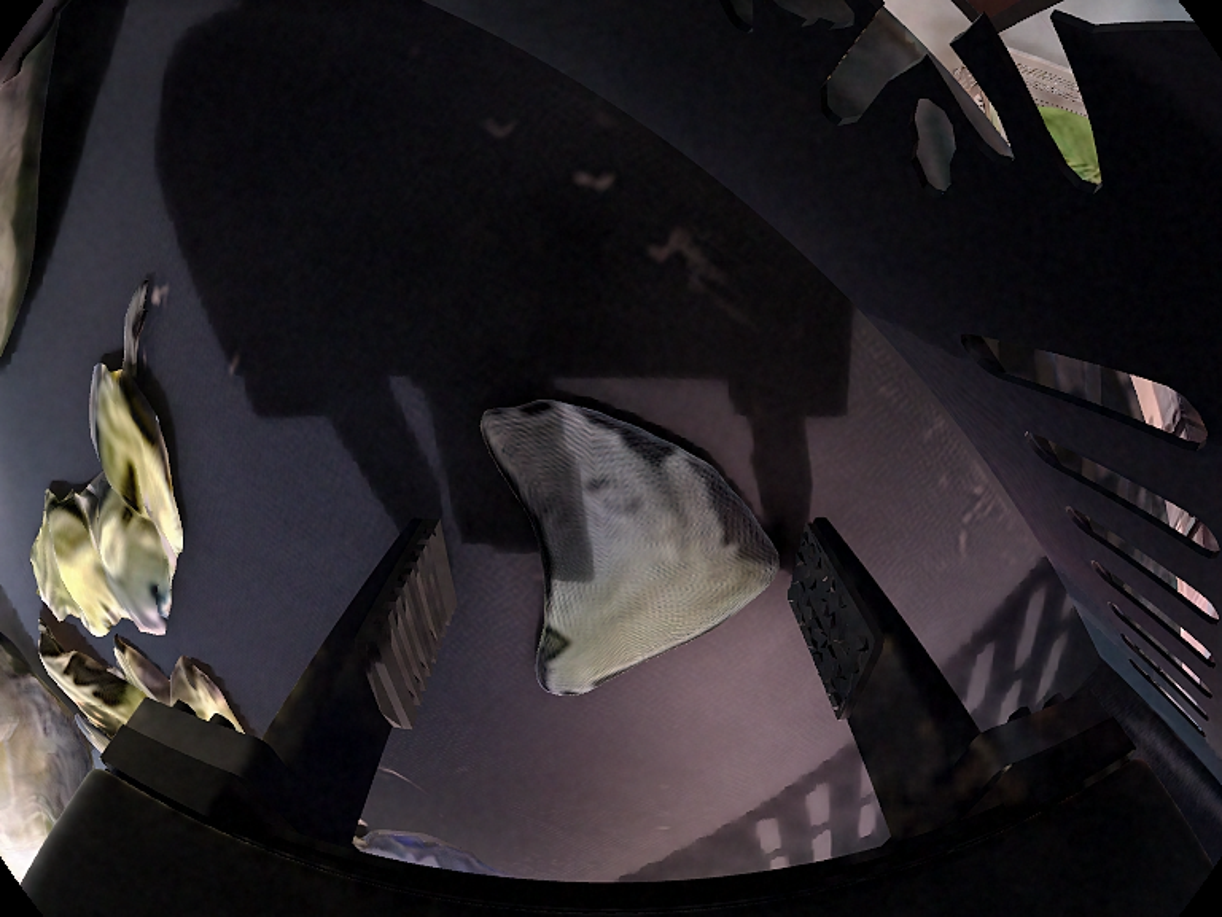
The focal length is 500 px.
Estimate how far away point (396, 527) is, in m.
0.11
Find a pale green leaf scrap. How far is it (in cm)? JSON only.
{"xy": [657, 535], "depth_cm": 10.8}
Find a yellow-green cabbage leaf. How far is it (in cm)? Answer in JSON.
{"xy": [105, 548], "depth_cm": 10.7}
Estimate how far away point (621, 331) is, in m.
0.10
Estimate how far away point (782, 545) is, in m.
0.12
